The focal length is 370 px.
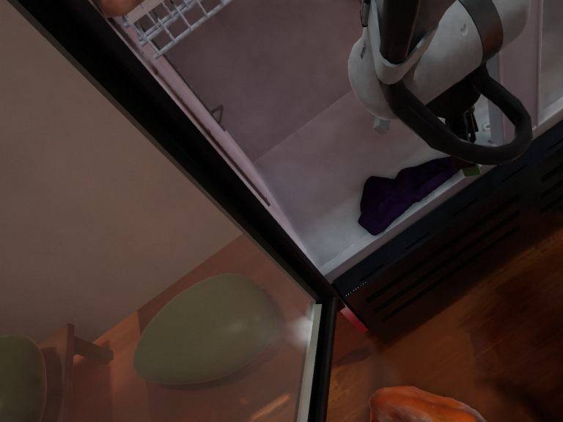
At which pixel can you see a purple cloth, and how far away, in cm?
(387, 198), 74.3 cm

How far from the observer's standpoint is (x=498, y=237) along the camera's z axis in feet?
2.684

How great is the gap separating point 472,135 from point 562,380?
590 mm

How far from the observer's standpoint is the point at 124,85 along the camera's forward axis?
0.341 m

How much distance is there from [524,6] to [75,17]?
390 millimetres

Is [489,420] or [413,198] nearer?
[413,198]

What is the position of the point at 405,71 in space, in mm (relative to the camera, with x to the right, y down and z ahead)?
(95, -107, 285)

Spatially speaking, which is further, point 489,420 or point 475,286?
point 475,286

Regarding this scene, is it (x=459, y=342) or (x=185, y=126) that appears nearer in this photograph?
(x=185, y=126)

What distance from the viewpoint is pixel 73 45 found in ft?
1.010

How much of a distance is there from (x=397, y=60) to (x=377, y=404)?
785mm

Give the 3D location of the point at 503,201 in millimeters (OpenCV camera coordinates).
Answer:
(437, -18, 733)

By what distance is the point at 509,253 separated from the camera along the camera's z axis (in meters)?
0.886

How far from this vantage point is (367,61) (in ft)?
1.114

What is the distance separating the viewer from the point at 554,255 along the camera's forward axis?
899 mm

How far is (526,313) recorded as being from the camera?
0.858m

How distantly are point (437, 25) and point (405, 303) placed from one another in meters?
0.687

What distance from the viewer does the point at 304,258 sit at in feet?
1.972
